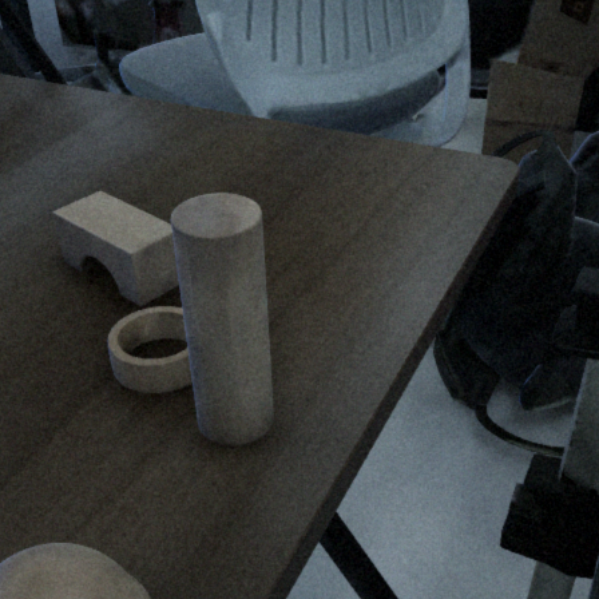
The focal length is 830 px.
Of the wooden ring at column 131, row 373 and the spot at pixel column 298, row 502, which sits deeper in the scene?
The wooden ring at column 131, row 373
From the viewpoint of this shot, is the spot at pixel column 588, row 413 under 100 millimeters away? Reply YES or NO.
NO
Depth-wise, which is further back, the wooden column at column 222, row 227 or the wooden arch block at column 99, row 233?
The wooden arch block
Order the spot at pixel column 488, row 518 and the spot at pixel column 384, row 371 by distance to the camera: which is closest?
The spot at pixel column 384, row 371
